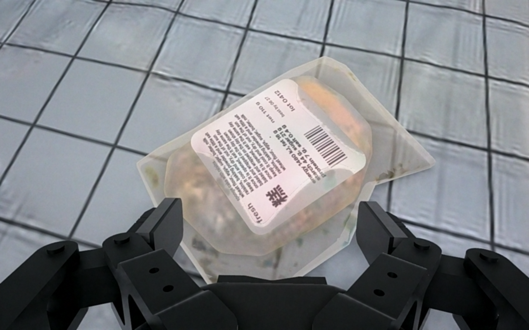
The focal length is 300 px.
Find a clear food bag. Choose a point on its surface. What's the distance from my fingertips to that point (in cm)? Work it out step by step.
Where the fingertips would meet: at (269, 212), depth ≈ 15.4 cm
Clear food bag: at (301, 175), depth ≈ 14.8 cm
Forward = object depth - fingertip depth = 14.8 - 15.4 = -0.6 cm
Right of the fingertips ≈ 1.5 cm
Down from the fingertips ≈ -1.9 cm
Distance = √(forward² + right² + down²) = √((-0.6)² + 1.5² + (-1.9)²) = 2.5 cm
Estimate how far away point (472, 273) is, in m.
0.094
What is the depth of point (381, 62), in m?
0.212
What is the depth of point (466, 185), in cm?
17.7
